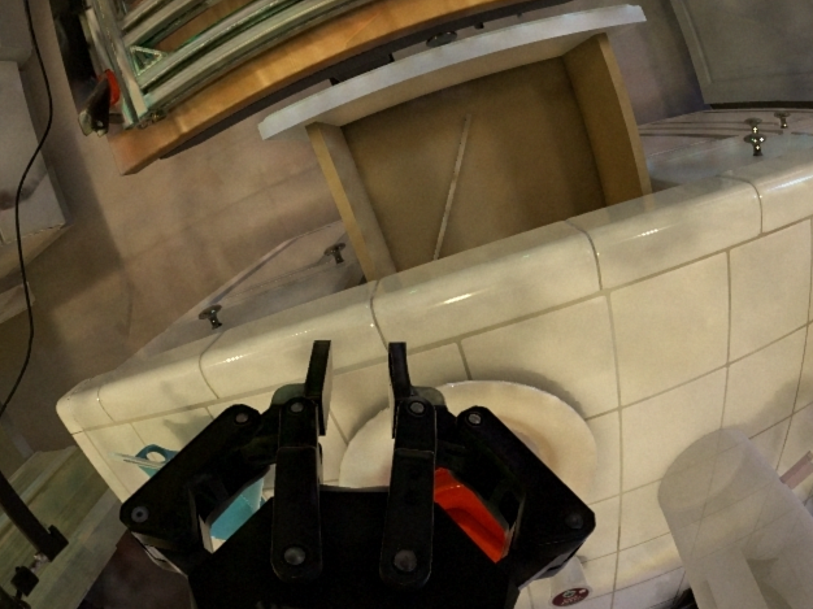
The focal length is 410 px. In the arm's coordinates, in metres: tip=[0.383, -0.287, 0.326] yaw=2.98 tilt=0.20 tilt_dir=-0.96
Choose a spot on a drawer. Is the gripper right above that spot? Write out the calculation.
Drawer: pixel (562, 162)
Spot straight below the gripper: (401, 229)
Gap right in the picture ≈ 0.175 m
Gap up in the picture ≈ 0.086 m
Picture right, in the arm's axes = (cos(yaw), sin(yaw)) = (cos(2.98), sin(2.98)) = (-0.987, 0.161)
Picture up, in the arm's axes = (-sin(yaw), cos(yaw)) = (-0.161, -0.987)
Move = gap right × picture right + gap up × picture up = 0.175 × (-0.987, 0.161) + 0.086 × (-0.161, -0.987) = (-0.187, -0.057) m
Target = tip + move = (0.383, -0.287) + (-0.187, -0.057) = (0.196, -0.344) m
Distance to move = √((-0.187)² + (-0.057)²) = 0.195 m
Lined up (within 0.02 m)? 0.195 ≥ 0.02, so no
